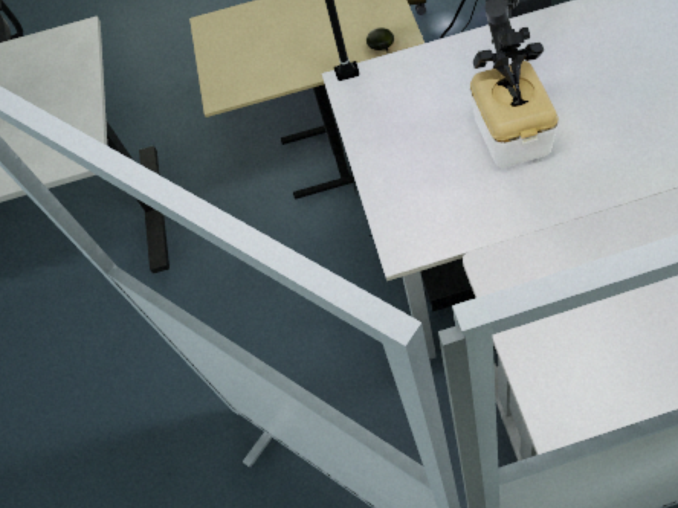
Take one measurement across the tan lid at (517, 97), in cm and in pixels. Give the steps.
Real span ≈ 18.6 cm
Endpoints: (482, 115), (543, 85)
Span in the image = sqrt((543 - 482)^2 + (115 - 85)^2) = 68 px
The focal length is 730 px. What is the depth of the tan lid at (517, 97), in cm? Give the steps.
Distance = focal length * real span / span in the image = 730 * 18.6 / 68 = 199.7 cm
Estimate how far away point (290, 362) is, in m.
2.661
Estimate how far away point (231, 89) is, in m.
2.479
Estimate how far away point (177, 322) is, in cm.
163.7
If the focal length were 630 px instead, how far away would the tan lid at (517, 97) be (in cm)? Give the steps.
Distance = focal length * real span / span in the image = 630 * 18.6 / 68 = 172.3 cm
